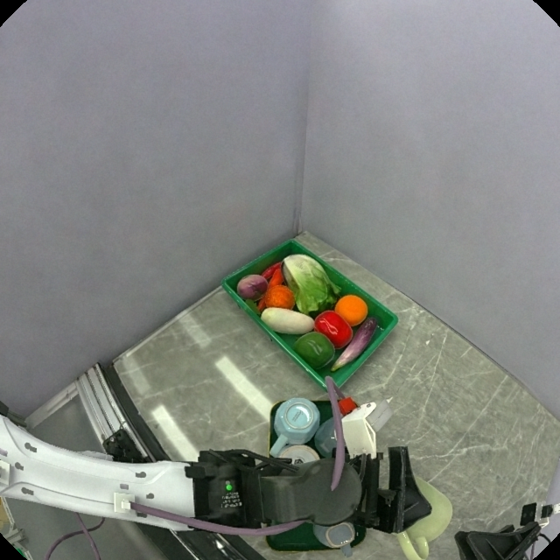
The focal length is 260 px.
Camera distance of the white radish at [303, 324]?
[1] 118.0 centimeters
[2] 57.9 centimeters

[2]

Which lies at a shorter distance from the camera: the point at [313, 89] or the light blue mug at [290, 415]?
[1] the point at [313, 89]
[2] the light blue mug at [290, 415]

[2]

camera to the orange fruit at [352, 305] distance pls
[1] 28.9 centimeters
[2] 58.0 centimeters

[2]

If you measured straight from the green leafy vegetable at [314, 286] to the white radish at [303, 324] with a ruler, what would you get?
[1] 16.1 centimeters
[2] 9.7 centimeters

[2]

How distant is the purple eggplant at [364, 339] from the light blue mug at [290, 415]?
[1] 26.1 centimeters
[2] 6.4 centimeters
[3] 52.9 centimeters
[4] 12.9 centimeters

[1]

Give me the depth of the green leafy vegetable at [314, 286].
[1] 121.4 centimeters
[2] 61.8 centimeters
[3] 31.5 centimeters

[2]

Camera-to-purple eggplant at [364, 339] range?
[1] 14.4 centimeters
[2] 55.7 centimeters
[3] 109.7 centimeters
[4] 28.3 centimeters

[2]

